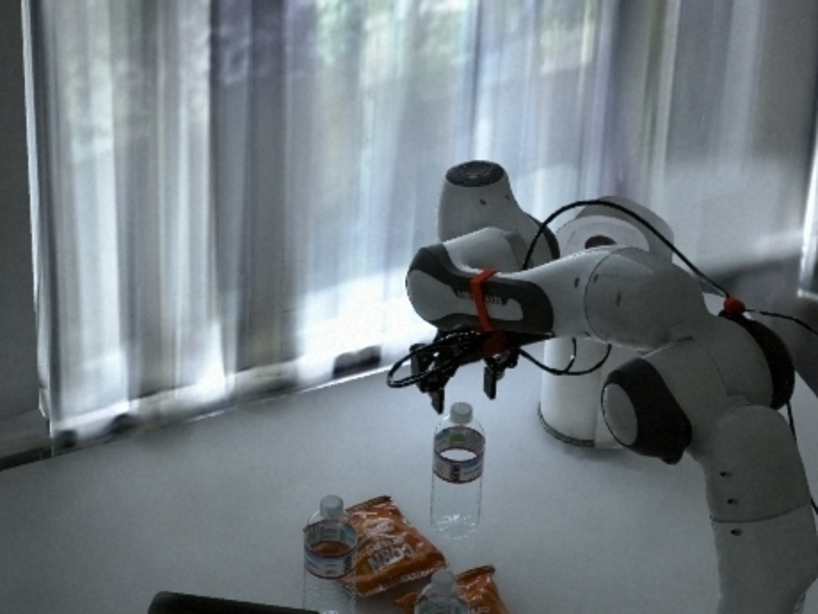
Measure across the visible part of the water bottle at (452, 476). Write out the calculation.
Real span: about 6.1 cm
Edges: (432, 475), (481, 479)
Apparent span = sqrt((481 - 432)^2 + (479 - 475)^2) = 49 px
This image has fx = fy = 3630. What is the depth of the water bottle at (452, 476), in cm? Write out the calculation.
Distance = focal length * real span / apparent span = 3630 * 6.1 / 49 = 451.9 cm
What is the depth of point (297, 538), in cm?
455.4
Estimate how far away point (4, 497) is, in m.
4.578
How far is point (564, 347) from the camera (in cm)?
462.4
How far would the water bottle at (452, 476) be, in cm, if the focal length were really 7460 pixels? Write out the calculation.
Distance = focal length * real span / apparent span = 7460 * 6.1 / 49 = 928.7 cm
